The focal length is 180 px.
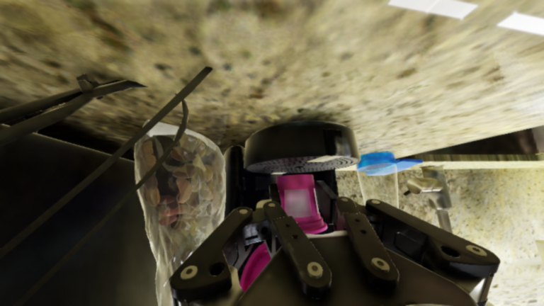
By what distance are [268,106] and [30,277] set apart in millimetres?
179

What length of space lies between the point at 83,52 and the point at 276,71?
8.4cm

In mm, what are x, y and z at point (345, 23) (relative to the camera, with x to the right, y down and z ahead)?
(27, -48, 66)

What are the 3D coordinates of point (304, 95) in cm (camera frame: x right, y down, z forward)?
(2.1, -3.7, 11.5)

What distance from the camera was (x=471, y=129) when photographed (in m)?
0.20

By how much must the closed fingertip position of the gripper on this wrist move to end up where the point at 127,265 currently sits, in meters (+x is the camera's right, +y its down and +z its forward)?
(-0.179, 0.086, 0.025)

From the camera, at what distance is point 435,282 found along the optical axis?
0.07 meters

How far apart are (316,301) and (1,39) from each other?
152 mm

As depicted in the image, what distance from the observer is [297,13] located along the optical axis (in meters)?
0.06

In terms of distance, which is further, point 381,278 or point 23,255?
point 23,255

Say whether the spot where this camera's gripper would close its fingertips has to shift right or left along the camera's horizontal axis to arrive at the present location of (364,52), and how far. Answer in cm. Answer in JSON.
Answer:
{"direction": "right", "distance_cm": 2.0}

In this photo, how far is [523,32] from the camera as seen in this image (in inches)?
2.89

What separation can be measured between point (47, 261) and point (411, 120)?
0.30 m

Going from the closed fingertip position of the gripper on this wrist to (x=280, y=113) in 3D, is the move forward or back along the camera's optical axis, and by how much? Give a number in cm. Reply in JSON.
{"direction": "back", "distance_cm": 2.8}

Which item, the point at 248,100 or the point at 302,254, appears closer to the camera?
the point at 302,254

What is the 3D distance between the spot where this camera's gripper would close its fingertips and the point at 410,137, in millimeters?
167

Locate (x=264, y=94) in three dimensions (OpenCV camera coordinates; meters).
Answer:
(-0.005, -0.037, 0.112)

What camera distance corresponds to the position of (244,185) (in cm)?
21.7

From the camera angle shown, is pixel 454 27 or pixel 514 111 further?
pixel 514 111

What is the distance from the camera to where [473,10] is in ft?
0.21

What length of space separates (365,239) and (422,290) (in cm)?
2.3

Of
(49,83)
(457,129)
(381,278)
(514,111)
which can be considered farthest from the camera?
(457,129)

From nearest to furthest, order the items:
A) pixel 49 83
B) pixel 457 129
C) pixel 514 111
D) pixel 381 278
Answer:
pixel 381 278
pixel 49 83
pixel 514 111
pixel 457 129

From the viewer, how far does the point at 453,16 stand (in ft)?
0.21

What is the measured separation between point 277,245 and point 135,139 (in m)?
0.08

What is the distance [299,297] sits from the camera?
0.06m

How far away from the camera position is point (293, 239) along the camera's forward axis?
8.1cm
